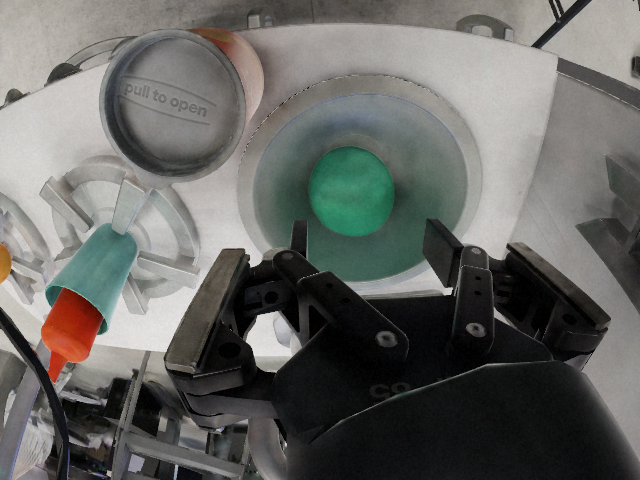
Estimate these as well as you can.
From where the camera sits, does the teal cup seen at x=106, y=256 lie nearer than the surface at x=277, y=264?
No.
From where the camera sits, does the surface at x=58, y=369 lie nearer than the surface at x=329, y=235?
Yes.
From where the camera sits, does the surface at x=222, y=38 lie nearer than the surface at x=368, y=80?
Yes.
